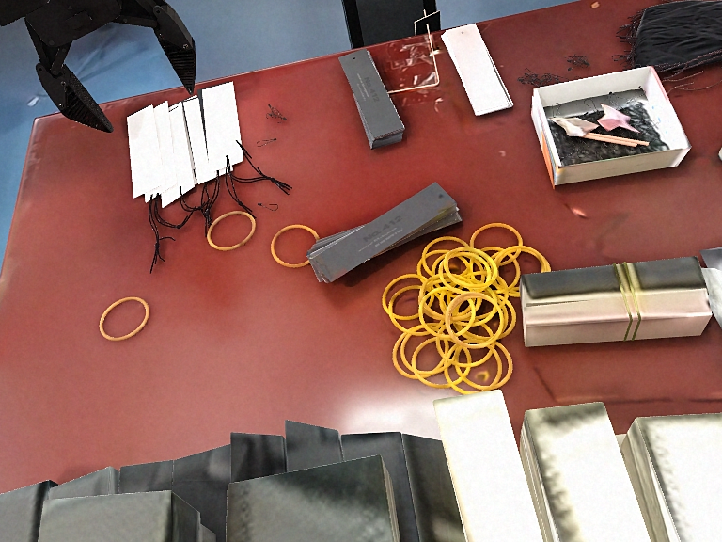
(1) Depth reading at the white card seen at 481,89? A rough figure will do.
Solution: Roughly 68 centimeters.
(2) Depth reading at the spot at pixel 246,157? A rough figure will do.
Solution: Roughly 70 centimeters.
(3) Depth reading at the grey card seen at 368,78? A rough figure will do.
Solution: Roughly 70 centimeters.
